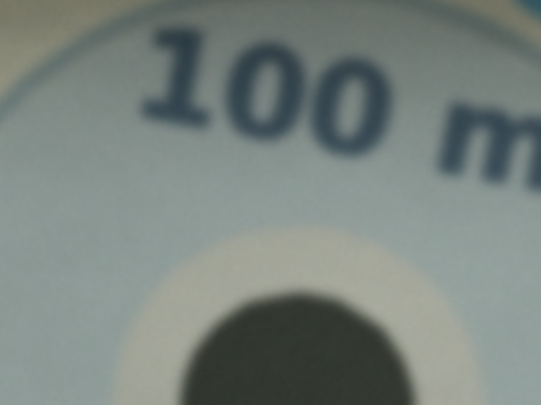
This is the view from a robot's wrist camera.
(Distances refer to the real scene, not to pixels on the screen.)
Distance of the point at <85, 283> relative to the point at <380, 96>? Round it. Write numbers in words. two centimetres
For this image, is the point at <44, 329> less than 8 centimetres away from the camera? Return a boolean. true
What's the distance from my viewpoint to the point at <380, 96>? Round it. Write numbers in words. six centimetres
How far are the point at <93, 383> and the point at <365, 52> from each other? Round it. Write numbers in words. two centimetres
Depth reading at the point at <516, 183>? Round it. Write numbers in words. six centimetres
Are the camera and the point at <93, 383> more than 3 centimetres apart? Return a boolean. true
